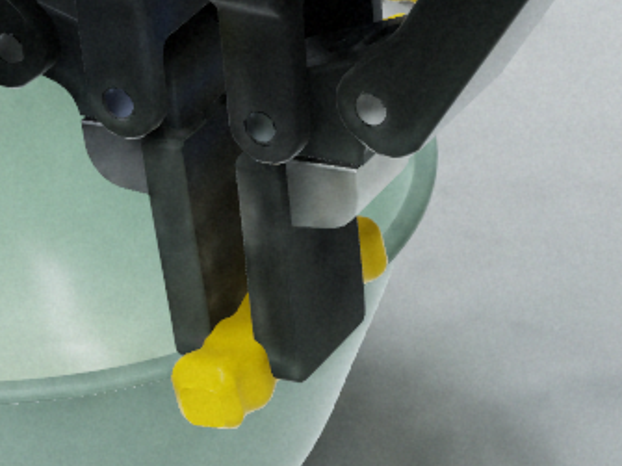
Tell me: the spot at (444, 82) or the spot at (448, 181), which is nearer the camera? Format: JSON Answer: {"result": "spot at (444, 82)"}
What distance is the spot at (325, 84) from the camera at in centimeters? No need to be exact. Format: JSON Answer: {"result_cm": 43}
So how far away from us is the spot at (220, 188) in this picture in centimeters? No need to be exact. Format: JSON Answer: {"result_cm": 46}
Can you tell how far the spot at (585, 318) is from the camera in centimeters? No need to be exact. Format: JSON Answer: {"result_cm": 70}
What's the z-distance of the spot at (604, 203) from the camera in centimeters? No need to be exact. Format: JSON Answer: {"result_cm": 74}
